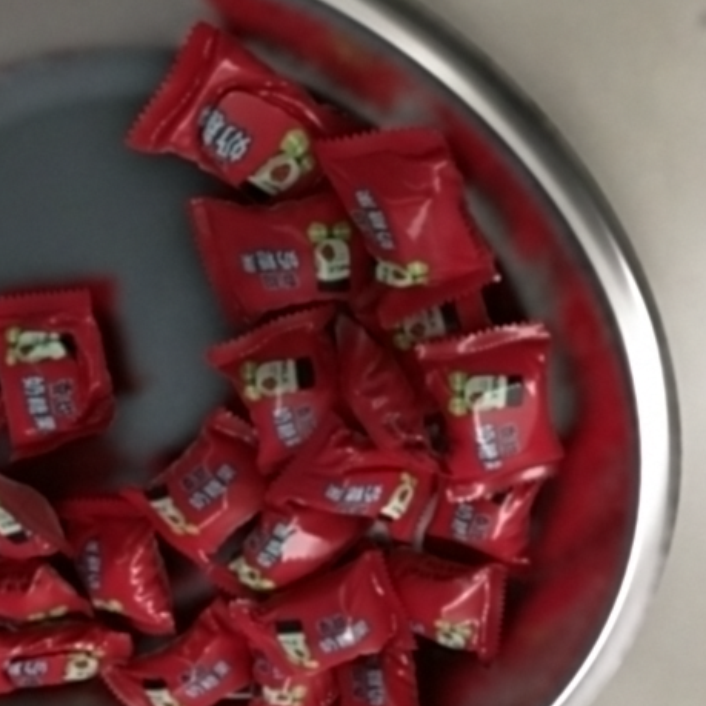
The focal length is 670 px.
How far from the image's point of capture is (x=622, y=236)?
0.375 ft

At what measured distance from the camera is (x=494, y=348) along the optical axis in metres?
0.15

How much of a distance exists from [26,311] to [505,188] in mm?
118

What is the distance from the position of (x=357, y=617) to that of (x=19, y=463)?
0.10 metres

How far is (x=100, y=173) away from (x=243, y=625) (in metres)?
0.12

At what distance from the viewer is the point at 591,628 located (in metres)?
0.15

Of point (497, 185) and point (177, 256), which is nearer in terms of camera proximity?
point (497, 185)

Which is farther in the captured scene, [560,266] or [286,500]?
[286,500]

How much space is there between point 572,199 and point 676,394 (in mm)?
45

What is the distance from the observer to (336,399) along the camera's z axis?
16.3 cm

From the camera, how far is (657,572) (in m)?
0.14

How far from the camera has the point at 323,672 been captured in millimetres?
198

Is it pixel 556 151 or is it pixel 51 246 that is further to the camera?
pixel 51 246

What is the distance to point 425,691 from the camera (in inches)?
7.55

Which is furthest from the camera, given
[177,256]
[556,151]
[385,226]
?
[177,256]

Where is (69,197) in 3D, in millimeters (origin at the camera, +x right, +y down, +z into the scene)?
(-65, -37, 163)

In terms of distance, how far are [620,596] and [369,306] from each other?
85mm

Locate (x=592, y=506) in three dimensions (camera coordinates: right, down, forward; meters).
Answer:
(0.056, 0.035, 0.150)

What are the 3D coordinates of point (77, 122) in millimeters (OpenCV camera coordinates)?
(-61, -52, 155)

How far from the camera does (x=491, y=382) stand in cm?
14.4

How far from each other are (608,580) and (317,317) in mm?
88

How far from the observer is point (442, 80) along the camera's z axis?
108mm

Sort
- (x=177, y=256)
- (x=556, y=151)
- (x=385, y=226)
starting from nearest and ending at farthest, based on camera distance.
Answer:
1. (x=556, y=151)
2. (x=385, y=226)
3. (x=177, y=256)
